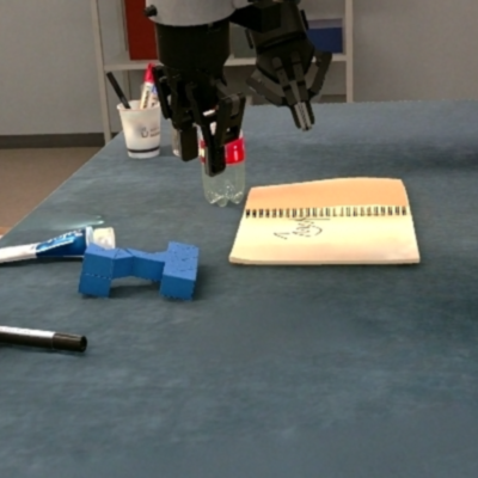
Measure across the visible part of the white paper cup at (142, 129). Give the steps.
Physical size ≈ 5.9 cm
Opposite edges: (123, 129), (159, 129)
Size in pixels = 159 - 123 = 36 px
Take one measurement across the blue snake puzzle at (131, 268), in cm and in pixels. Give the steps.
Physical size ≈ 11.9 cm
Opposite edges: (82, 267), (196, 271)
Size in pixels = √((196 - 82)² + (271 - 267)²) = 114 px
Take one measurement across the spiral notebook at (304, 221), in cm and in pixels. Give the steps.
Physical size ≈ 20.5 cm
Opposite edges: (241, 221), (412, 221)
Size in pixels = 412 - 241 = 171 px
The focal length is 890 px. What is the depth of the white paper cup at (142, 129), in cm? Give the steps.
Depth = focal length × physical size / size in pixels = 890 × 5.9 / 36 = 145.9 cm
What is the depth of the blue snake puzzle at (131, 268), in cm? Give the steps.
Depth = focal length × physical size / size in pixels = 890 × 11.9 / 114 = 92.9 cm
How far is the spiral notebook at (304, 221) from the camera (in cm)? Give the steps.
Depth = focal length × physical size / size in pixels = 890 × 20.5 / 171 = 106.7 cm
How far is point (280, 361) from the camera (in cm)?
77.9
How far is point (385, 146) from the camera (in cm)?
141.2
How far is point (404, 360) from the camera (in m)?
0.765
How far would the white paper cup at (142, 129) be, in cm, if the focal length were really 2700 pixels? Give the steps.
Depth = focal length × physical size / size in pixels = 2700 × 5.9 / 36 = 442.5 cm
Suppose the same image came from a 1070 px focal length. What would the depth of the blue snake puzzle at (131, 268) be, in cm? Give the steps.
Depth = focal length × physical size / size in pixels = 1070 × 11.9 / 114 = 111.7 cm
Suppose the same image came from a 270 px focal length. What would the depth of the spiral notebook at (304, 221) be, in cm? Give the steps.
Depth = focal length × physical size / size in pixels = 270 × 20.5 / 171 = 32.4 cm
